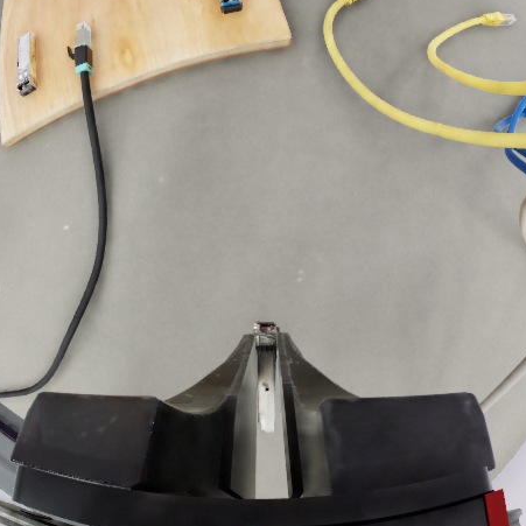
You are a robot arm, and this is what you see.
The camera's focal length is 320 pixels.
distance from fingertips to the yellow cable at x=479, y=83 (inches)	5.9
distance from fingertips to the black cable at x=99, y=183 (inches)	5.7
